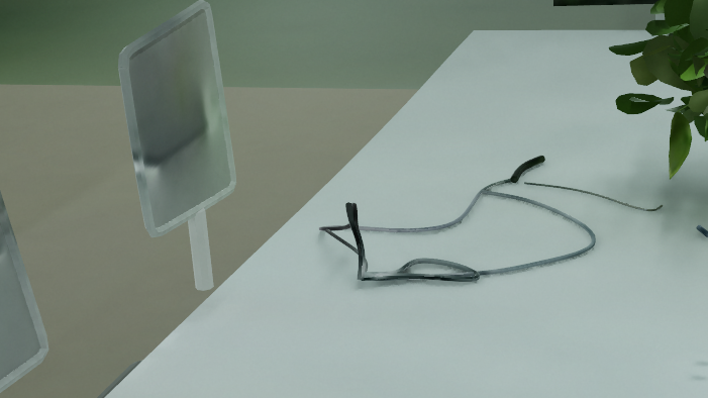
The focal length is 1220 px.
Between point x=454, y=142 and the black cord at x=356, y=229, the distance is 0.6 meters.
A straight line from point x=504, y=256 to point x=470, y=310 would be 0.2 meters long.
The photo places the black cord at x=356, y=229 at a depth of 1.5 meters.
